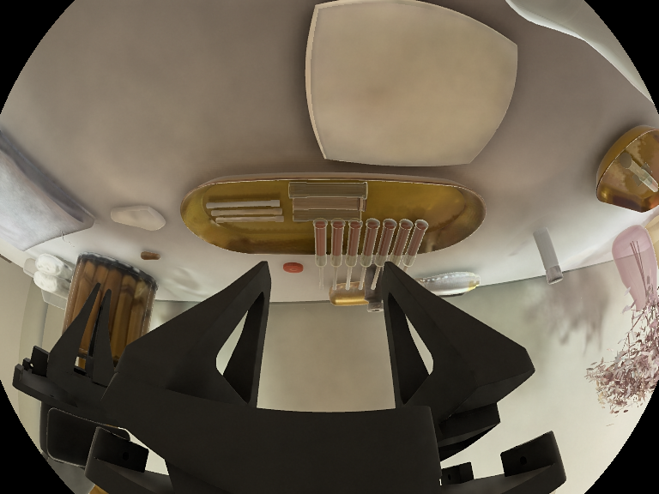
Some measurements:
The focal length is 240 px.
how far between point (456, 157) and the red filled tube at (320, 262)
(Unit: metres) Digits only.
0.122
Where along the depth axis is point (456, 157), counting from the camera in metres? Digits only.
0.105
What's the camera's distance to the red filled tube at (320, 262) in metres? Digits only.
0.188
